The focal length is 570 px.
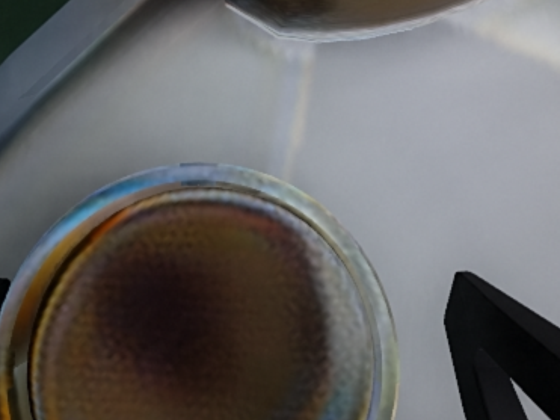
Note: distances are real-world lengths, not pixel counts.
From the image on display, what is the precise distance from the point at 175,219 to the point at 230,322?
0.067 ft

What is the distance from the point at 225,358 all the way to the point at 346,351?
0.069 ft

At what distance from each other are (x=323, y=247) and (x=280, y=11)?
52 mm

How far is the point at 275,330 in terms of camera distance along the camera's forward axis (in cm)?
10.0

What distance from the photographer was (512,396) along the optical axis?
4.14 inches

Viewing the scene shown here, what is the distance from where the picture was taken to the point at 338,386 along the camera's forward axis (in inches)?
3.93

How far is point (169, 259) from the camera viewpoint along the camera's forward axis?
0.099 m

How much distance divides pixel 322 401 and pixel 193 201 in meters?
0.040

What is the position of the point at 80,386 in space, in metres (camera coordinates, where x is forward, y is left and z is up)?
(0.097, 0.033, -0.029)

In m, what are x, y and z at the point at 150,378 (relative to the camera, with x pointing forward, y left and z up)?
(0.099, 0.022, -0.028)

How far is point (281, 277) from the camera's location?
100 mm

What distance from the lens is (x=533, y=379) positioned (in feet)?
0.287

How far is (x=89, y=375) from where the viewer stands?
97 mm

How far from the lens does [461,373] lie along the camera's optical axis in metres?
0.113
